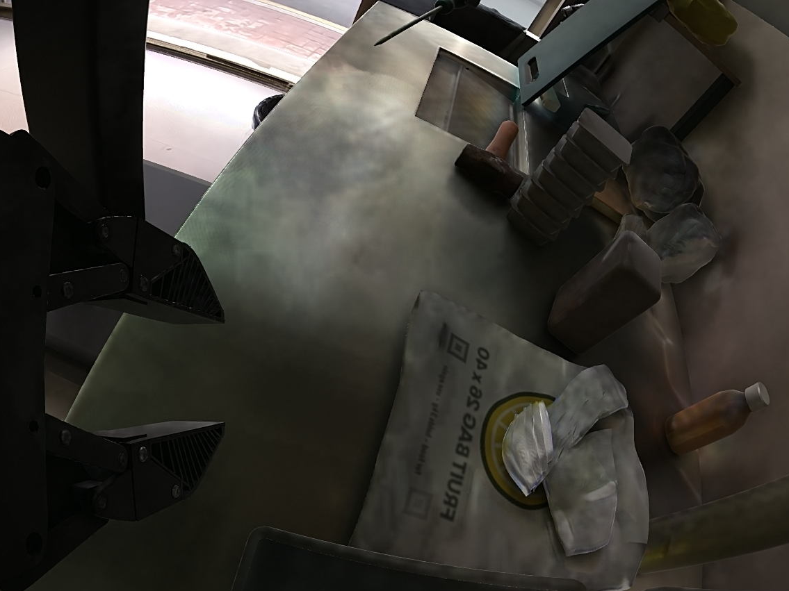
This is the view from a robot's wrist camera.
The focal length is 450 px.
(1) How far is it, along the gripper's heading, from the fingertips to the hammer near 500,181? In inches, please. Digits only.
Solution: 11.7
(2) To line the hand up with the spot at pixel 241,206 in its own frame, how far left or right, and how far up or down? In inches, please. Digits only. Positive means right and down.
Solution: (-2.0, -5.8)
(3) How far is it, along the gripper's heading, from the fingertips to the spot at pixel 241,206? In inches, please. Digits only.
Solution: 6.3
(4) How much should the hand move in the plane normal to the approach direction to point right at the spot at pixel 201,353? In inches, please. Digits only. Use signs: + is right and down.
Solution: (-2.0, -0.8)
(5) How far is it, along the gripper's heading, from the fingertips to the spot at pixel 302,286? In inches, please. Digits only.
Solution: 6.1
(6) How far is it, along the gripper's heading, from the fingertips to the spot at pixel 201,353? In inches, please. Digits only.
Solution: 3.9
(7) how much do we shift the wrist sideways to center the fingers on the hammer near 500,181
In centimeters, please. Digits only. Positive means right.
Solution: 19.7
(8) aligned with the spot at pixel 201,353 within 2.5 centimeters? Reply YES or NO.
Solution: NO
